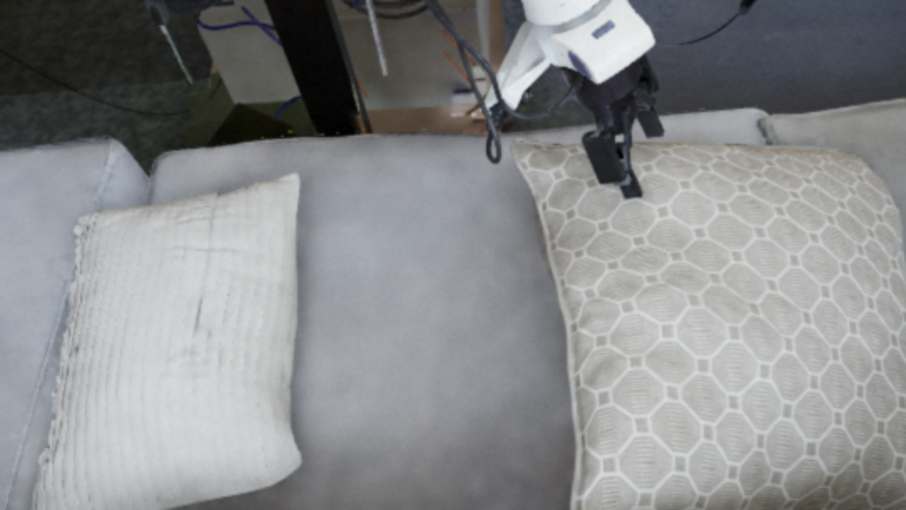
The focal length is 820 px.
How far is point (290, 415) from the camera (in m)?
0.964
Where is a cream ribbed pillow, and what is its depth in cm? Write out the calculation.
Pixel: (219, 388)
Edges: (162, 204), (163, 509)
Apparent size = sqrt((163 - 162)^2 + (509 - 204)^2) = 305 px
Real size ≈ 35.1 cm
Depth = focal length * real size / apparent size = 820 * 35.1 / 305 = 94.4 cm
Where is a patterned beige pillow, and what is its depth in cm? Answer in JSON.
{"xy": [676, 300], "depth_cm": 79.0}
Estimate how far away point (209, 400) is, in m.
0.865
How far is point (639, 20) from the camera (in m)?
0.722
